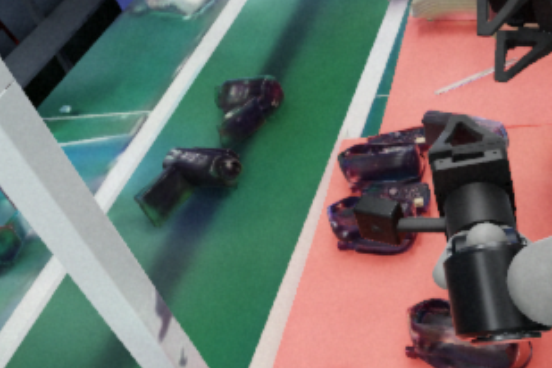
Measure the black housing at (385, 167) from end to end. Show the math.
Real size: about 11.1 cm
Edges: (339, 167), (424, 167)
Size in pixels = 424 - 339 = 85 px
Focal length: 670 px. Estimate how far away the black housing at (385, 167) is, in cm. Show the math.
Distance from the camera = focal length * real size / size in pixels = 670 * 11.1 / 85 = 87.5 cm
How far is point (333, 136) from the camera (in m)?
1.047
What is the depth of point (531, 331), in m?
0.427
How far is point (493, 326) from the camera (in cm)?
42.7
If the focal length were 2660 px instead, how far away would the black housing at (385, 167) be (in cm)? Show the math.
Distance from the camera = focal length * real size / size in pixels = 2660 * 11.1 / 85 = 347.4 cm
